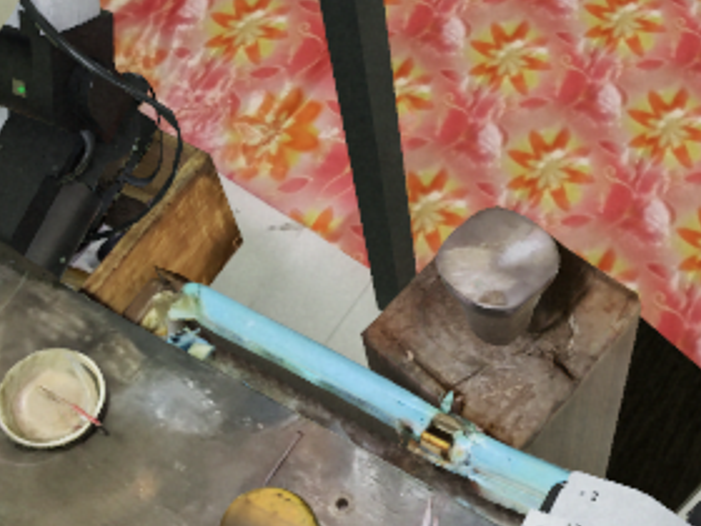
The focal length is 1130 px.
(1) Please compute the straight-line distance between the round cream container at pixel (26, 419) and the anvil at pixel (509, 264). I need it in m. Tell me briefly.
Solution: Estimated: 0.33 m.
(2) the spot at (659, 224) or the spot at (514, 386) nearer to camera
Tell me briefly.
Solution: The spot at (514, 386).
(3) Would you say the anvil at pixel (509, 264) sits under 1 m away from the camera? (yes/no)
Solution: yes
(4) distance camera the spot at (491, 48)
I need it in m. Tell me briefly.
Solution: Estimated at 1.77 m.
